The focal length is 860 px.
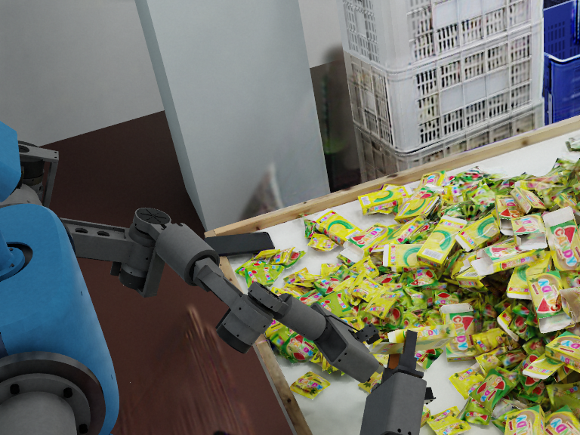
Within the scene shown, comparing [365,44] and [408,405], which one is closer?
[408,405]

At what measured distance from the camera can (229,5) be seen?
9.357ft

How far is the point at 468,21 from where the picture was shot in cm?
280.5

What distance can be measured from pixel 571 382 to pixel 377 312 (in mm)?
390

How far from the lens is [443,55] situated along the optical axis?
9.221 ft

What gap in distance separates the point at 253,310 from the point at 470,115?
185.8cm

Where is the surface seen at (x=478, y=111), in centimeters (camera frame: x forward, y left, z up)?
(298.8, -65.2, 36.7)

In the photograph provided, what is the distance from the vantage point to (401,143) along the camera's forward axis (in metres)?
2.899

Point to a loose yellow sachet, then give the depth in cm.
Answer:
[309,384], 156.8 cm

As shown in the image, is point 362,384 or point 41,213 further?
point 362,384

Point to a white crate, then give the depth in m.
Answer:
[455,83], 2.889 m

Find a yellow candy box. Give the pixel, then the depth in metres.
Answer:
(335,226), 1.937 metres

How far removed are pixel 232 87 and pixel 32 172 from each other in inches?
64.59

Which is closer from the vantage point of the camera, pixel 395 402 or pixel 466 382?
pixel 395 402

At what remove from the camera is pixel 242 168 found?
10.358ft

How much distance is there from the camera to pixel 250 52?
2953 millimetres

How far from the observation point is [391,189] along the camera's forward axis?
2.024 meters

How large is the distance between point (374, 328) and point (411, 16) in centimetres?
149.0

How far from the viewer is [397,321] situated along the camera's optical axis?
1.629 metres

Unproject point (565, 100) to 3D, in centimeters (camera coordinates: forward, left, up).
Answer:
(316.4, -100.8, 42.7)
